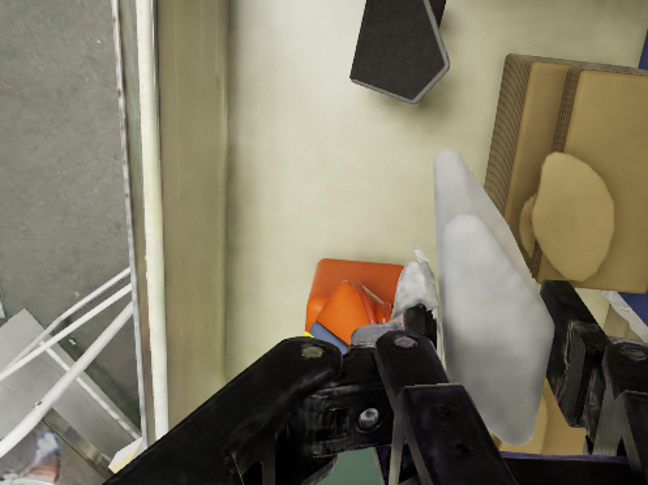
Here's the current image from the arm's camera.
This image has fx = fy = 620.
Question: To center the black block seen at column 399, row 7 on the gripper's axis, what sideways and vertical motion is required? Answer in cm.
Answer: 2 centimetres left, then 8 centimetres up

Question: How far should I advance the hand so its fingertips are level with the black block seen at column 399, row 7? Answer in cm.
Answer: about 21 centimetres

